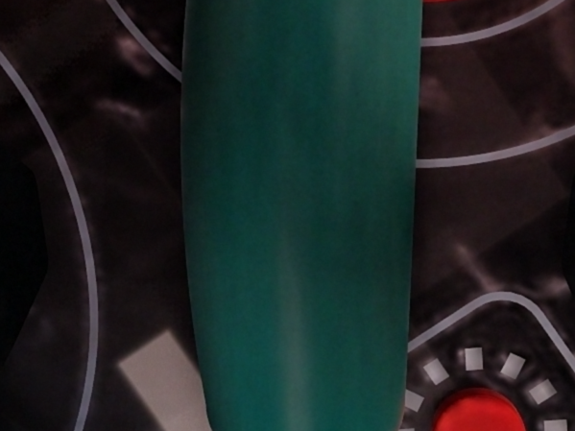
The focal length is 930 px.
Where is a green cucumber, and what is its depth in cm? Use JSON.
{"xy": [303, 56], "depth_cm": 8.9}
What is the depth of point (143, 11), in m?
0.115
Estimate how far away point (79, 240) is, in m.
0.118
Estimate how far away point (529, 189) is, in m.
0.116
